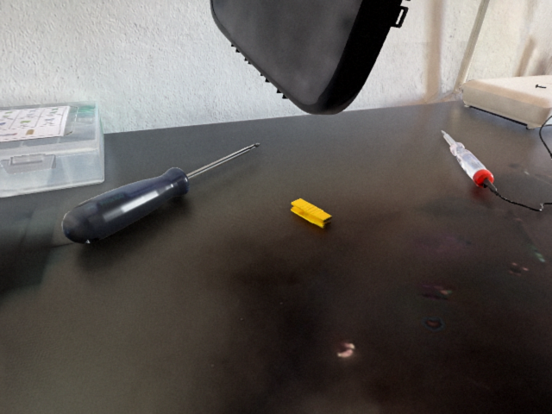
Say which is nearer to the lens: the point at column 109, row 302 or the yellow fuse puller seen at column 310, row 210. the point at column 109, row 302
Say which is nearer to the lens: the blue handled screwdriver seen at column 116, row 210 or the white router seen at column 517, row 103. the blue handled screwdriver
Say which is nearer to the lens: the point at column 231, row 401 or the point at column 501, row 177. the point at column 231, row 401
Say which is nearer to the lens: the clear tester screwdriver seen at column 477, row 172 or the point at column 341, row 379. the point at column 341, row 379
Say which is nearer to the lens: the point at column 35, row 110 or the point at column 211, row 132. the point at column 35, row 110
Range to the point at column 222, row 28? 26.2cm
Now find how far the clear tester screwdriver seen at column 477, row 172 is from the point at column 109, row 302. 28.6cm
